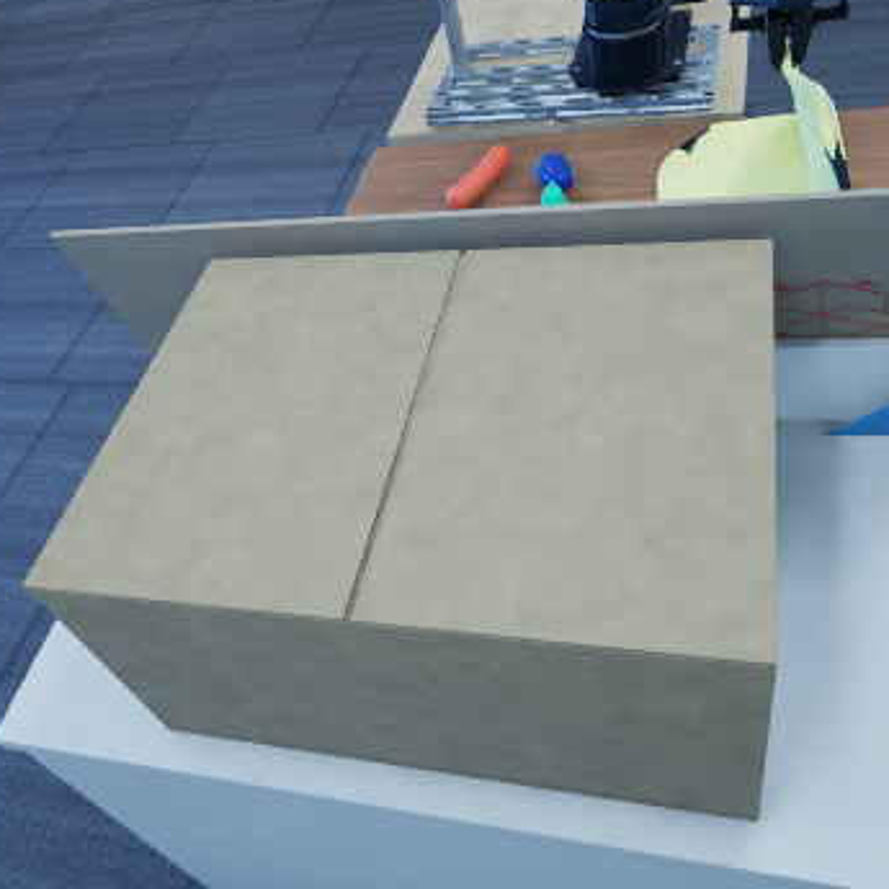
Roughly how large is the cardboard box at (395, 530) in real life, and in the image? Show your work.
True size ≈ 49.7 cm
Edge pixels: (54, 530), (774, 530)
Size in the image = 774 − 54 = 720 px
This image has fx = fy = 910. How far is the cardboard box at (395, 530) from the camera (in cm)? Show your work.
Depth = focal length × true size ÷ size in the image = 910 × 49.7 ÷ 720 = 62.8 cm
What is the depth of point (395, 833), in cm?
80.2
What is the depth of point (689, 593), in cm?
52.4
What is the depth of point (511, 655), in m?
0.55
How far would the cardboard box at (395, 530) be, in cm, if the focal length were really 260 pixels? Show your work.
Depth = focal length × true size ÷ size in the image = 260 × 49.7 ÷ 720 = 17.9 cm
